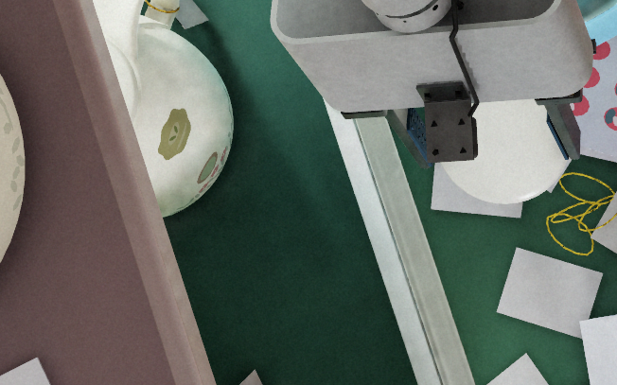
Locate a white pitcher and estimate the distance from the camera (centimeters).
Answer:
(193,139), 132.1 centimeters

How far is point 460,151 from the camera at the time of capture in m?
1.103

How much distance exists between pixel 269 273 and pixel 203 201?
0.236 feet

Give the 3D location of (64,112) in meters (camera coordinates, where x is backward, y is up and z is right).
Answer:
(-0.736, 0.030, -0.091)

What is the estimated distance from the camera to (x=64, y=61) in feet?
2.420

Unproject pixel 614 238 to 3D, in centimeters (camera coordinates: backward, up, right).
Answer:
(-140.1, -3.3, 21.8)

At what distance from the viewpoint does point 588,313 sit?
1.401m

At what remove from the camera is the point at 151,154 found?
1274 millimetres

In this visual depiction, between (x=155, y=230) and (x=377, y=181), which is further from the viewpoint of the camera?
(x=377, y=181)

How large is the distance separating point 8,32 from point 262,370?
720 mm

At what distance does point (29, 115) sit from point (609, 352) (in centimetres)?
71.5

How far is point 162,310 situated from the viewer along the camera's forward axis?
0.727m

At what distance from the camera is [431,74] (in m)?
1.088

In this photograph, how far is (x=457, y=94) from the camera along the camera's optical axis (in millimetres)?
1095

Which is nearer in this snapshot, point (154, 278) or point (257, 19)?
point (154, 278)

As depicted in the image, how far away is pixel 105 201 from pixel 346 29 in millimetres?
355

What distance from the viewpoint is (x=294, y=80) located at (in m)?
1.441
